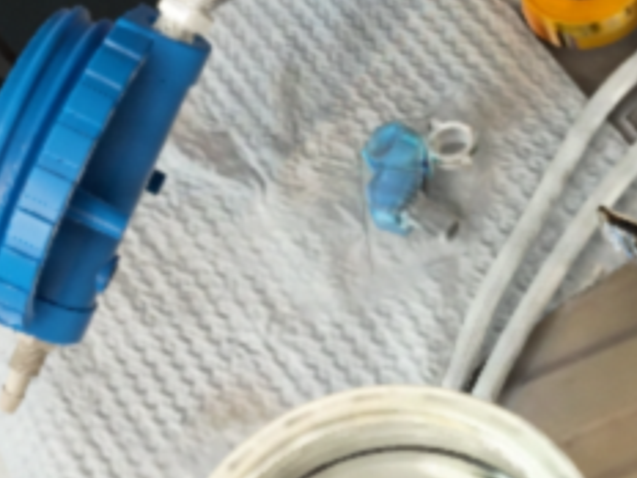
| the long white tubing at pixel <602, 100> depth (from camera) | 69 centimeters |
| the blue filter housing cap at pixel <37, 240> camera distance | 53 centimeters |
| camera range to the spot at pixel <141, 385> | 69 centimeters |
